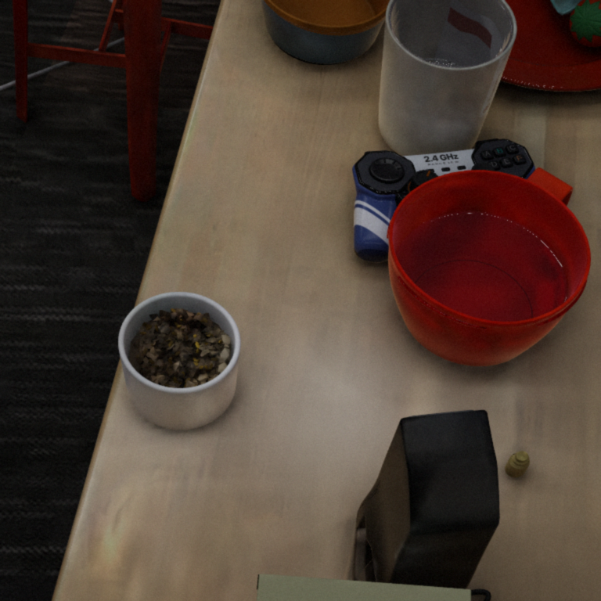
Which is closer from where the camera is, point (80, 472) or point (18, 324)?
point (80, 472)

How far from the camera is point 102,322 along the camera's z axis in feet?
7.06

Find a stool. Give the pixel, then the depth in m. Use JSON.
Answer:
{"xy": [147, 41], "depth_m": 2.015}

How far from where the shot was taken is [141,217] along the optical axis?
7.453ft

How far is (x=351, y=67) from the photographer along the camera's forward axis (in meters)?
1.15

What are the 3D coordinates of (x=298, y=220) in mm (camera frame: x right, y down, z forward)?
(-2, -61, 1056)

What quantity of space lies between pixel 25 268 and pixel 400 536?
1.50m

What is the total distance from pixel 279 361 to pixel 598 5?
16.76 inches

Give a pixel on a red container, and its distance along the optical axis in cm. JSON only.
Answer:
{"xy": [494, 235], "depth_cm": 100.9}

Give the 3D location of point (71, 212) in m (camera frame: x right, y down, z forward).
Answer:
(-0.376, -0.145, 2.266)

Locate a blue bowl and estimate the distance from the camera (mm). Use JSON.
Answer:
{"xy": [300, 49], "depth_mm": 1134}

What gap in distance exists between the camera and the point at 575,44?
1.18 meters

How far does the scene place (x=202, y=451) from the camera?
36.81 inches

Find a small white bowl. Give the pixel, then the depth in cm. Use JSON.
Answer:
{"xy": [196, 402], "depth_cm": 91.1}

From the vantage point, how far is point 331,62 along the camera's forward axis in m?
1.15

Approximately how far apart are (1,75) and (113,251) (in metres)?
0.43

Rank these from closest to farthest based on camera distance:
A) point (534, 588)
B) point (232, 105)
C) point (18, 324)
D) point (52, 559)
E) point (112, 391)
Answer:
point (534, 588) < point (112, 391) < point (232, 105) < point (52, 559) < point (18, 324)

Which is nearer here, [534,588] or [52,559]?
[534,588]

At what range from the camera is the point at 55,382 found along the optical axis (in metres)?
2.09

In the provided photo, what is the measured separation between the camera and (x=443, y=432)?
0.77 m

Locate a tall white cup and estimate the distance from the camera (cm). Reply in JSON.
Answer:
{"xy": [453, 122], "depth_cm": 104.6}

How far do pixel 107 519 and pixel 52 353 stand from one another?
1240 mm
